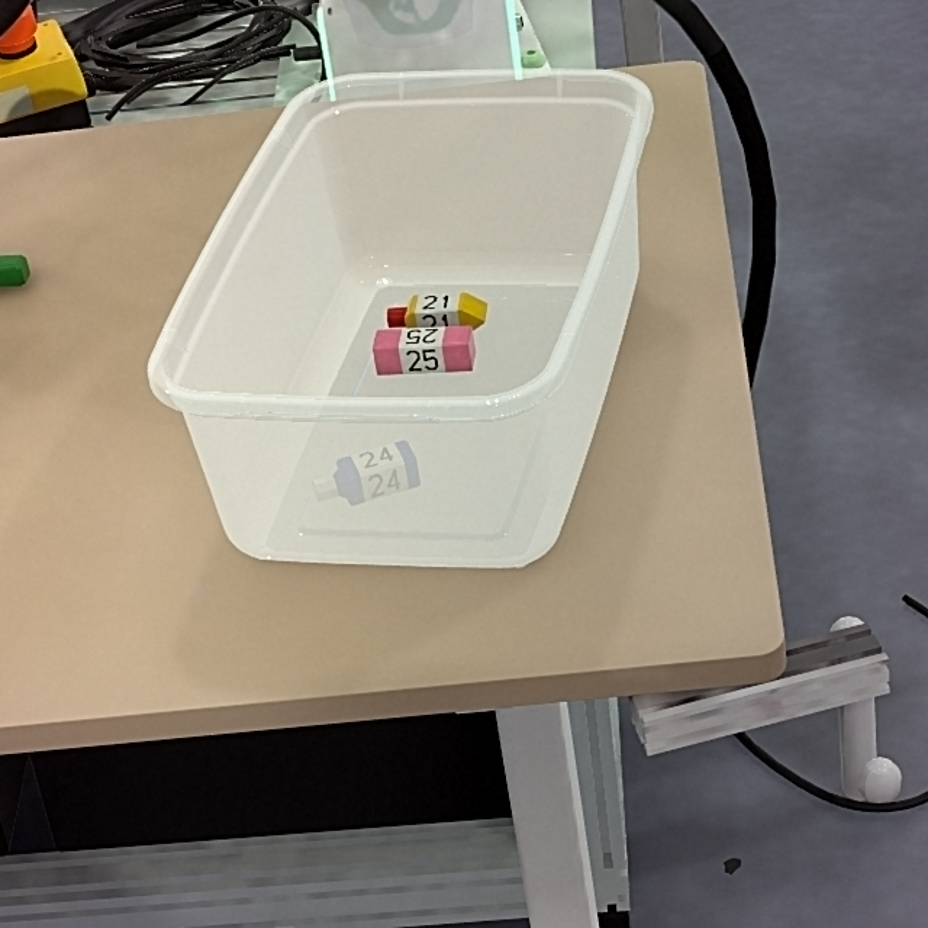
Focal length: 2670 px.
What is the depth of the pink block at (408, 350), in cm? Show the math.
Real size ≈ 5.7 cm
Opposite edges: (372, 352), (475, 348)
Size in the image = √((475 - 372)² + (352 - 348)²) = 103 px
Distance = focal length · real size / size in the image = 2670 · 5.7 / 103 = 147.8 cm
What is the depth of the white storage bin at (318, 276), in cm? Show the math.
Real size ≈ 23.7 cm
Opposite edges: (181, 291), (623, 331)
Size in the image = √((623 - 181)² + (331 - 291)²) = 444 px
Distance = focal length · real size / size in the image = 2670 · 23.7 / 444 = 142.5 cm
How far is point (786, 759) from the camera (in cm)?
248.5
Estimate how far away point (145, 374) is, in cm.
151.9
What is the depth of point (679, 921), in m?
2.334
